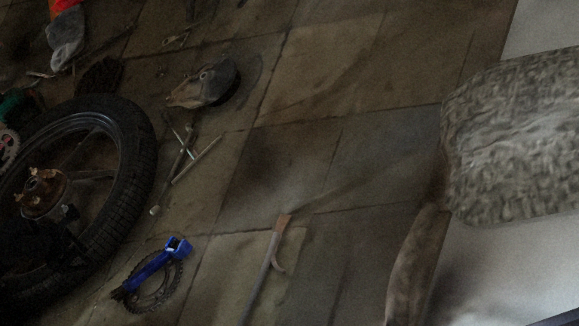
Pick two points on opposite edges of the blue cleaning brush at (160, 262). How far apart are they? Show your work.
Physical span ≈ 21.5 cm
Edges: (117, 301), (186, 240)
Span in pixels = √((186 − 117)² + (301 − 240)²) = 92 px
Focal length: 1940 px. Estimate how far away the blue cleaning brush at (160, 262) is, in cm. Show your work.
Distance from the camera = focal length × physical span / span in pixels = 1940 × 21.5 / 92 = 453.4 cm
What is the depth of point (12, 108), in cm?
496.1
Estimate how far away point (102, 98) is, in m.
4.714
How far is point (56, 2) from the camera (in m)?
5.194
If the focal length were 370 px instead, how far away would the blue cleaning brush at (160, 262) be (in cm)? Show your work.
Distance from the camera = focal length × physical span / span in pixels = 370 × 21.5 / 92 = 86.5 cm
